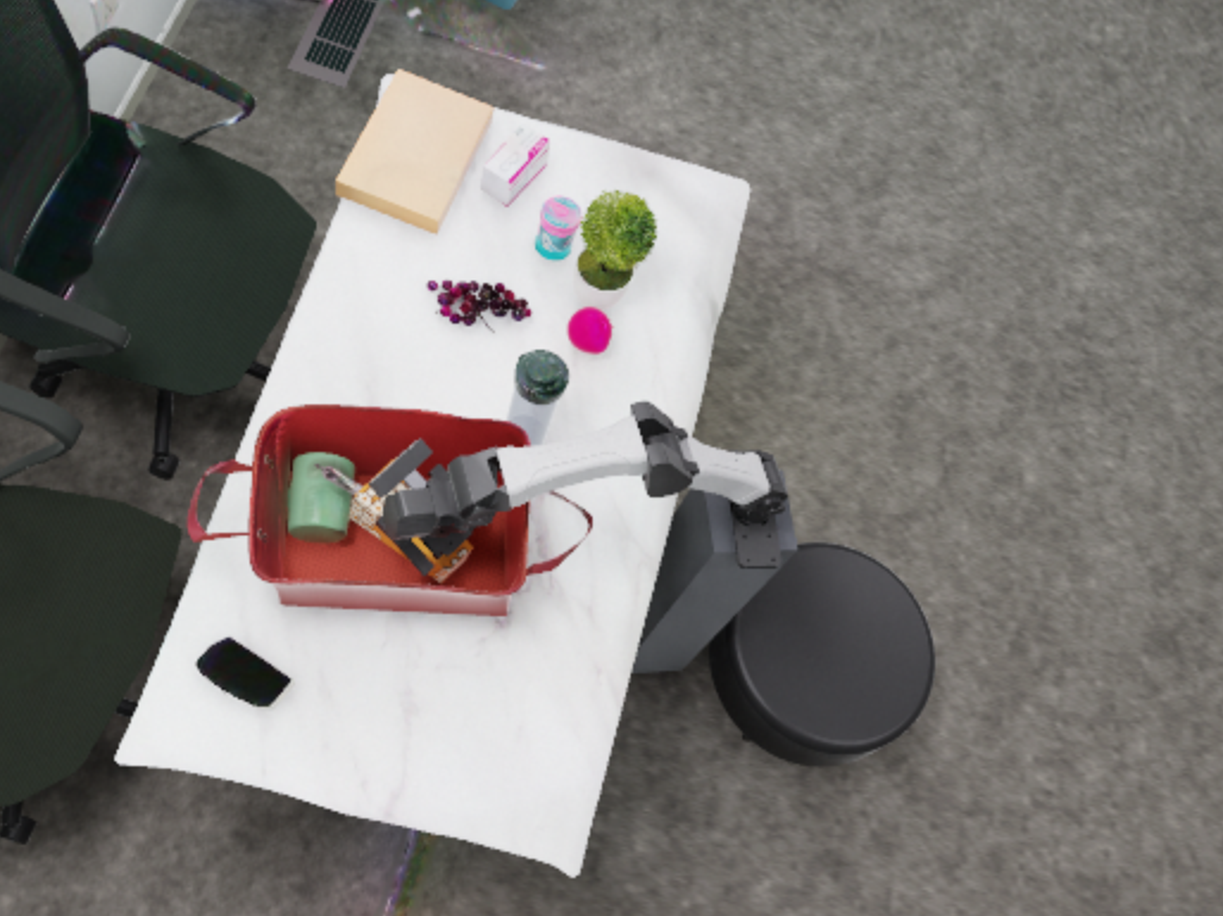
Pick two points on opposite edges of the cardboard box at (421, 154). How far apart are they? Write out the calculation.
Real size ≈ 18.3 cm
Edges: (366, 128), (465, 175)
Size in the image = √((465 - 366)² + (175 - 128)²) = 110 px
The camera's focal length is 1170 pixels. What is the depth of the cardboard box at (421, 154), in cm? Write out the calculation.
Distance = focal length · real size / size in the image = 1170 · 18.3 / 110 = 194.6 cm
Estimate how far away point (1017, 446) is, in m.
2.92
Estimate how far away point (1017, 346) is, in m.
3.05
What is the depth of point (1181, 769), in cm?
266.0
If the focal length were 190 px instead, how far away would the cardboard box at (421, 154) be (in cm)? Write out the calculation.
Distance = focal length · real size / size in the image = 190 · 18.3 / 110 = 31.6 cm
